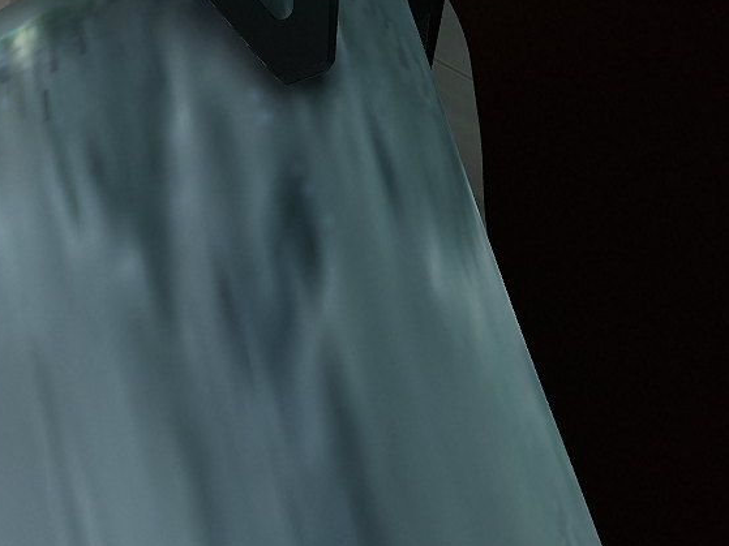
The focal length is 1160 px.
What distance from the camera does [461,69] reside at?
461 mm

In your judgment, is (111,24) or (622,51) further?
(622,51)

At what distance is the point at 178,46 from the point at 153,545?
136 millimetres

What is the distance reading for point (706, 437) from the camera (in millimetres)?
735

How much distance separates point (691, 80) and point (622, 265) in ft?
0.442

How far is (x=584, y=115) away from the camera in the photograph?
860 millimetres

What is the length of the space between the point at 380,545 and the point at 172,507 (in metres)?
0.046

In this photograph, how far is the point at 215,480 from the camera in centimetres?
24.7

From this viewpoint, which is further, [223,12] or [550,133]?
[550,133]

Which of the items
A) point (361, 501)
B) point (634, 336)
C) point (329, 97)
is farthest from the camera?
point (634, 336)

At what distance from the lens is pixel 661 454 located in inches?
29.63

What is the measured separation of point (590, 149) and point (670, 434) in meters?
0.220

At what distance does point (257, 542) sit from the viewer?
0.782 ft

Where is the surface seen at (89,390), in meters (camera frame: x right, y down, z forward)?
(-0.064, 0.027, 0.266)

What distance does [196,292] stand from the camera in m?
0.270

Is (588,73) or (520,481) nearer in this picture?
(520,481)

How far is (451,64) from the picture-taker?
457 mm

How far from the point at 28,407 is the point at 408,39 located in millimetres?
141

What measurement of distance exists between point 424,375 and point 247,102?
89 millimetres

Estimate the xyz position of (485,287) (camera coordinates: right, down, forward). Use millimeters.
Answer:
(29, 3, 277)

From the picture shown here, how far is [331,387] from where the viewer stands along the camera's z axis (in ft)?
0.830

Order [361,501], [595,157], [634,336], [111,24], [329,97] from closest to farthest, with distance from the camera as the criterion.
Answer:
[361,501] < [329,97] < [111,24] < [634,336] < [595,157]

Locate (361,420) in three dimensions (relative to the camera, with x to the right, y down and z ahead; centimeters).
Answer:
(-0.1, 3.2, 24.9)
